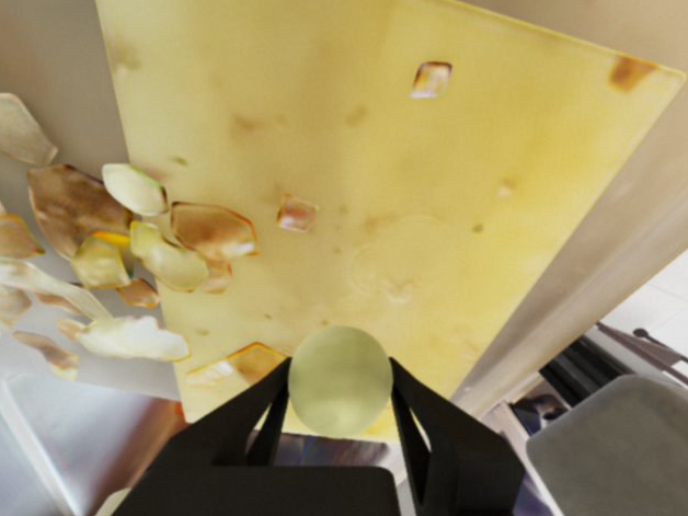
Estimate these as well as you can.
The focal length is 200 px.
What is the depth value of the peeled vegetable seen at x=334, y=366 in cm?
=> 10.7 centimeters.
the depth at the brown vegetable peel seen at x=187, y=221 in cm?
=> 12.8 centimeters.
Who is nearer to the camera, the spot at x=25, y=343 or the spot at x=536, y=267?
=> The spot at x=536, y=267.
what depth is the spot at x=329, y=115 at
In cm, please.
=> 10.8 centimeters.
